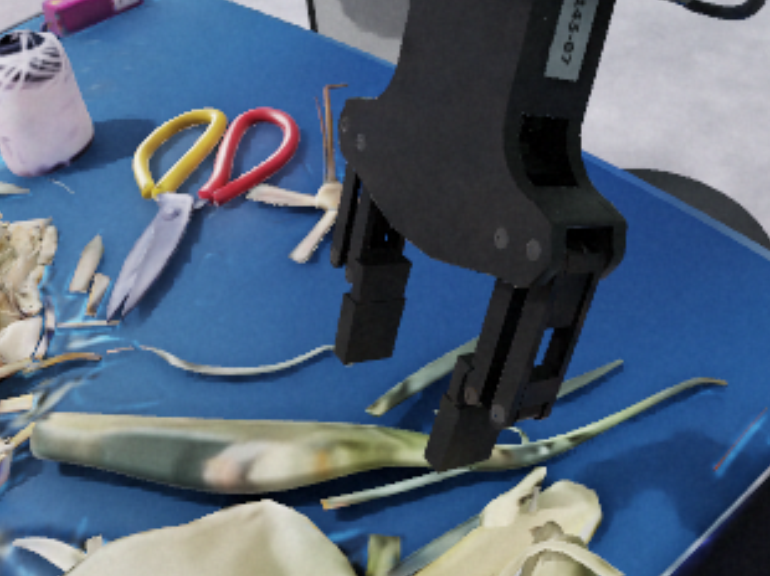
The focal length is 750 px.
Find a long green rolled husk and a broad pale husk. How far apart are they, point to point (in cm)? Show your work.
Long green rolled husk: at (262, 463), depth ≈ 29.8 cm
Broad pale husk: at (239, 567), depth ≈ 27.7 cm
Offset across the image ≈ 3.8 cm
Depth offset = 29.8 - 27.7 = 2.1 cm
Straight-line distance = sqrt(offset across the image^2 + depth offset^2) = sqrt(3.8^2 + 2.1^2) = 4.3 cm
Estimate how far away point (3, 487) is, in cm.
32.9
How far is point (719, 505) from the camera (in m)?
0.286
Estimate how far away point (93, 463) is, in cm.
31.4
